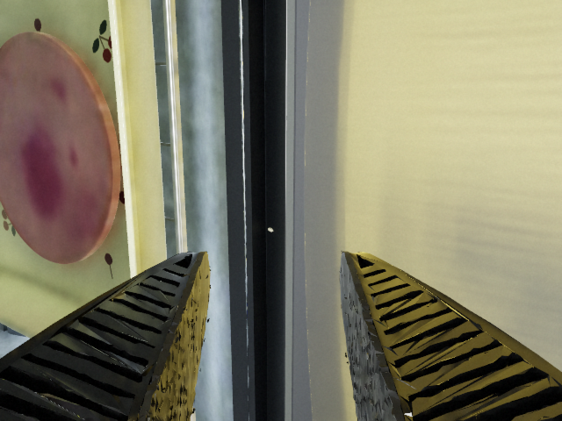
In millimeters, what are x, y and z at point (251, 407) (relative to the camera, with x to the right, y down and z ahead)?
(-11, 74, 210)

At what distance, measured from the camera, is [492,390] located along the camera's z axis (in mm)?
76

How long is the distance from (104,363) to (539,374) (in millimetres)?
61

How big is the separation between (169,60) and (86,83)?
35mm

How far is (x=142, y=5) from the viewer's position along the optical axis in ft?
0.53

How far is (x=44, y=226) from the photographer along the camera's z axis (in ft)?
0.72

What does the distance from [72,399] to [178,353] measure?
0.02m

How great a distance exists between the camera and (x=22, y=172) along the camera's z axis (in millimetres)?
222

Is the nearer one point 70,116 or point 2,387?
point 2,387

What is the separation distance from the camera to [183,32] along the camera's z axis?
0.664ft

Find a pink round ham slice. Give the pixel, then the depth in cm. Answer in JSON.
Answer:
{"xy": [39, 142], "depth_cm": 21.0}

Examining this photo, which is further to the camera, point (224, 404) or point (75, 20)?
point (224, 404)

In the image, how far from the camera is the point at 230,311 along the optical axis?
20.6 centimetres

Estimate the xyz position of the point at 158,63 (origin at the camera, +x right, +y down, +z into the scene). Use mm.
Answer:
(-38, -46, 172)

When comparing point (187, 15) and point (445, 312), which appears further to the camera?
point (187, 15)

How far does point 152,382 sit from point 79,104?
14.0 cm

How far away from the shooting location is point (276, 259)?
194 millimetres

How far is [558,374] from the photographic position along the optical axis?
76mm
